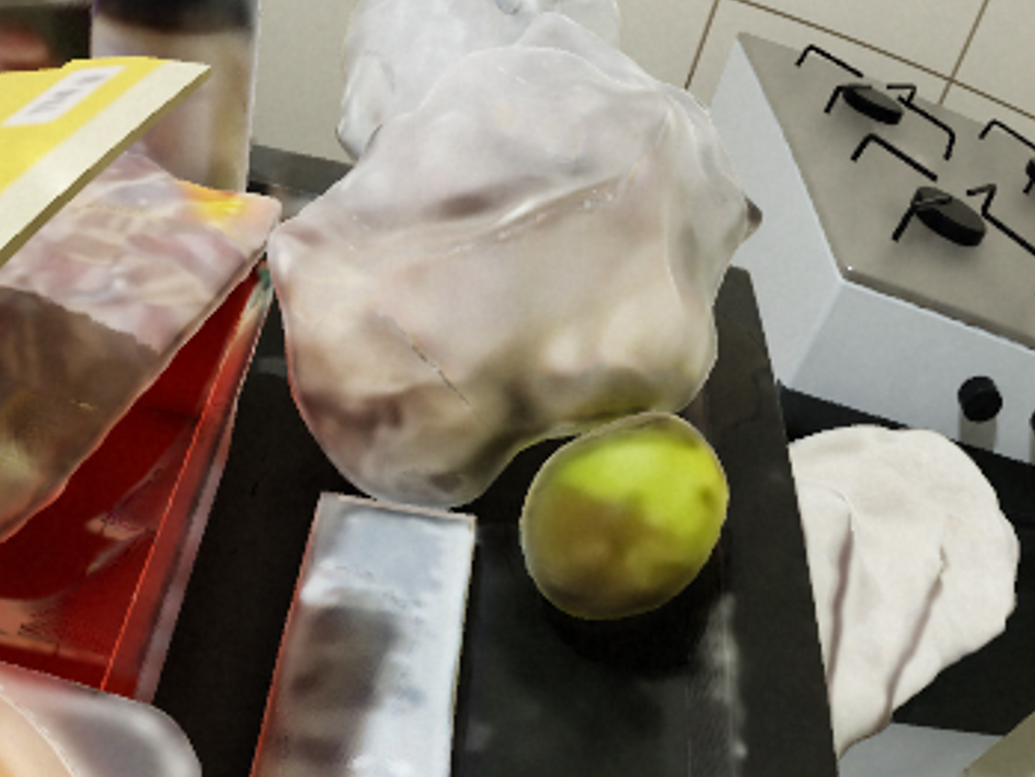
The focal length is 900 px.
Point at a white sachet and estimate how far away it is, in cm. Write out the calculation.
Pixel: (357, 701)
Endpoints: (279, 652), (456, 682)
Span in the image = sqrt((456 - 279)**2 + (682 - 652)**2) = 180 px
True span ~ 3.6 cm
Depth = focal length * true span / span in the image = 900 * 3.6 / 180 = 18.0 cm
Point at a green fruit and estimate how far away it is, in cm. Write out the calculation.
Pixel: (588, 499)
Endpoints: (528, 566), (723, 469)
Span in the image = sqrt((723 - 528)**2 + (566 - 469)**2) = 218 px
True span ~ 4.6 cm
Depth = focal length * true span / span in the image = 900 * 4.6 / 218 = 19.0 cm
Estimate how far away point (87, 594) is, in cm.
18.1
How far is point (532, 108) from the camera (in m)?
0.15
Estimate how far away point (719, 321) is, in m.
0.28
